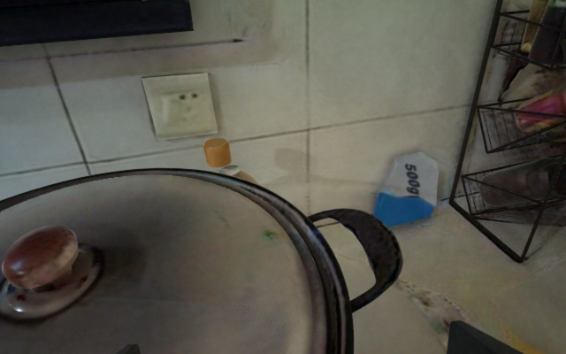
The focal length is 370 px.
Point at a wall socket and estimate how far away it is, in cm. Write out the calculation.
Pixel: (169, 102)
Edge pixels: (174, 74), (185, 137)
Size in the image = sqrt((185 - 174)^2 + (137 - 74)^2) = 64 px
True size: about 8.8 cm
Distance = focal length * true size / size in the image = 370 * 8.8 / 64 = 50.9 cm
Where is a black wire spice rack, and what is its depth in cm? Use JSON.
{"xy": [522, 59], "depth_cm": 55.2}
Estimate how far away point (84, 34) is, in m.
0.38
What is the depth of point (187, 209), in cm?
28.9
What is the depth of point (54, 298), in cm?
20.8
